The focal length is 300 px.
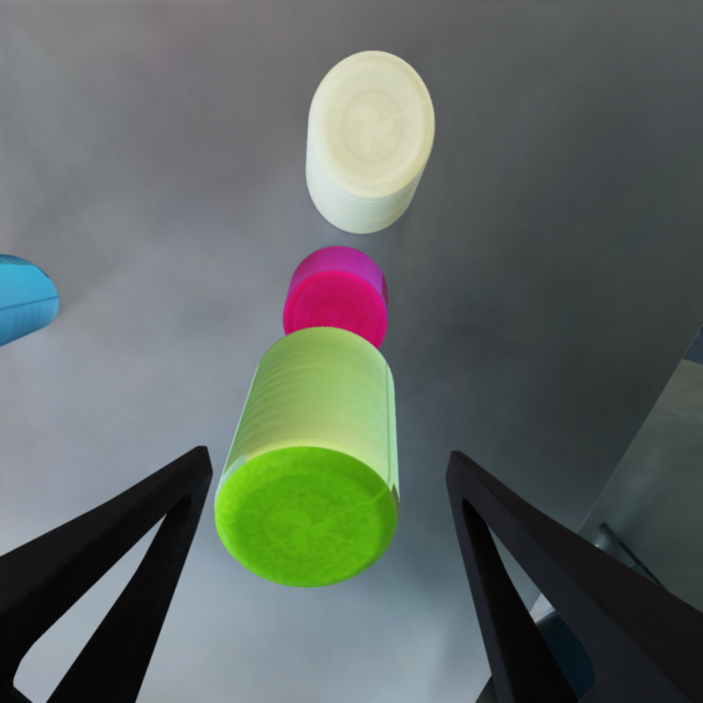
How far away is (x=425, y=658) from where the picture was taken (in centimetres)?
37.7

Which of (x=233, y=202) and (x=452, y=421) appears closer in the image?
(x=233, y=202)

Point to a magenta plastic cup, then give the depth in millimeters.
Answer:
(329, 274), 144 millimeters

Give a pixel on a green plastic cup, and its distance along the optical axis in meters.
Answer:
[303,409], 0.091 meters

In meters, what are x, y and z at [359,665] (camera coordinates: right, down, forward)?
(0.010, 0.394, 0.379)

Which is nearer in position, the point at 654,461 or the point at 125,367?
the point at 125,367

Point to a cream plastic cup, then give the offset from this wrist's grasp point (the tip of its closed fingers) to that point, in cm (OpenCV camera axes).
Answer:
[375, 136], offset (1.7, -12.8, 1.9)

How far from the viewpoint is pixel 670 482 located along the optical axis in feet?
4.054

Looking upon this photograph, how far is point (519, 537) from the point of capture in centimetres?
6.7

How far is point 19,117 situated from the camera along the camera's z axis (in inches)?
7.47

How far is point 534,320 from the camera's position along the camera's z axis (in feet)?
0.783

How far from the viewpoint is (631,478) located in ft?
4.019

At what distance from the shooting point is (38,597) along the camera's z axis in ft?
0.157

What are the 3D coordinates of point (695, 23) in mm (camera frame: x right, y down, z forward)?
(206, -196, 181)

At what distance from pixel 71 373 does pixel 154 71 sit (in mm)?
226

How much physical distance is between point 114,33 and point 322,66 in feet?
0.400

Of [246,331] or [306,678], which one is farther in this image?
[306,678]

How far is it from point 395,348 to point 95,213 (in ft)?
0.766

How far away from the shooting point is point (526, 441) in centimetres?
27.5

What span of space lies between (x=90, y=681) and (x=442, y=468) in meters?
0.262
